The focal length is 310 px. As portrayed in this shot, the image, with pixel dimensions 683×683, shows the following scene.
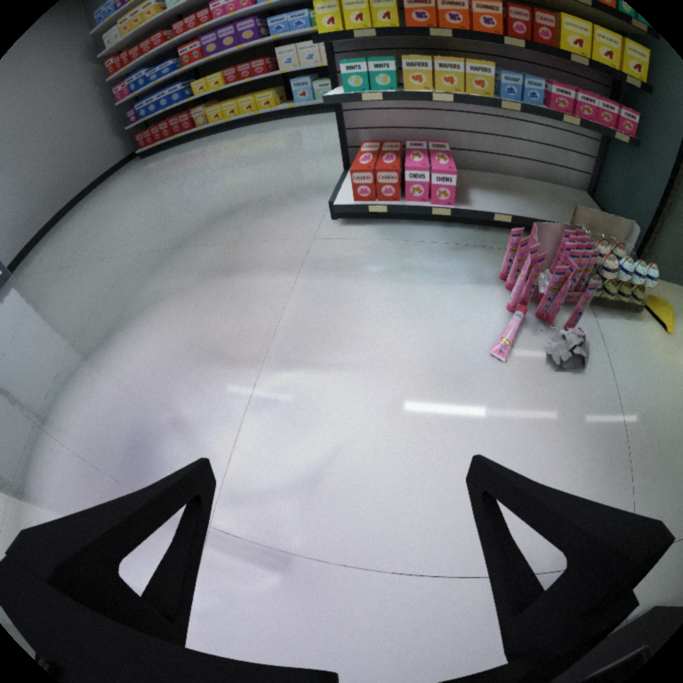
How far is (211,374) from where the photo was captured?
25.09 inches

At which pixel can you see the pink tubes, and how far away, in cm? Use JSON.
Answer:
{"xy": [518, 262], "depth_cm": 59.8}

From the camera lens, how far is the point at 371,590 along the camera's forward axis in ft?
1.172

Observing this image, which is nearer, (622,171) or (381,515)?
(381,515)

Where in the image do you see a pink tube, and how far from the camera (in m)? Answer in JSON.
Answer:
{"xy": [508, 333], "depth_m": 0.578}

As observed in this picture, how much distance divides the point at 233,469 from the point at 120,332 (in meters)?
0.618

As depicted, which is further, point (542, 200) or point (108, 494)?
point (542, 200)

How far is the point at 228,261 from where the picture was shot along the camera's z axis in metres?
0.883

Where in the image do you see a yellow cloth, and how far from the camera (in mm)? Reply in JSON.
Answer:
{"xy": [657, 306], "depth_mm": 550}

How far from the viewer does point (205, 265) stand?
0.894 meters

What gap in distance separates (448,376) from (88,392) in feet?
3.078

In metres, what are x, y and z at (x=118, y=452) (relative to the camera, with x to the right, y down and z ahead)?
(-0.513, 0.255, 0.540)

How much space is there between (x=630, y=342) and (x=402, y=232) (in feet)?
2.360

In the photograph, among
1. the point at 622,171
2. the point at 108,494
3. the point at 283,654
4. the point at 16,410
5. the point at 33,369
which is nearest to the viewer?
the point at 283,654

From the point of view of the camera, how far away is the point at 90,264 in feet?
3.705

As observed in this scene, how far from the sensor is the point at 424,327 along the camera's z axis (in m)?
0.638

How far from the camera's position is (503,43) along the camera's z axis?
0.413 metres

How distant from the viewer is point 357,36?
49.3 cm

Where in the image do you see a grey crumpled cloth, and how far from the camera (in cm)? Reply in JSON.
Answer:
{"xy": [563, 351], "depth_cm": 50.9}

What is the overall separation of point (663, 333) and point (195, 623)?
1.291 meters

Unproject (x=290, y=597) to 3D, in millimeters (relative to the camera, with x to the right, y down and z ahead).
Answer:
(-81, 406, 360)
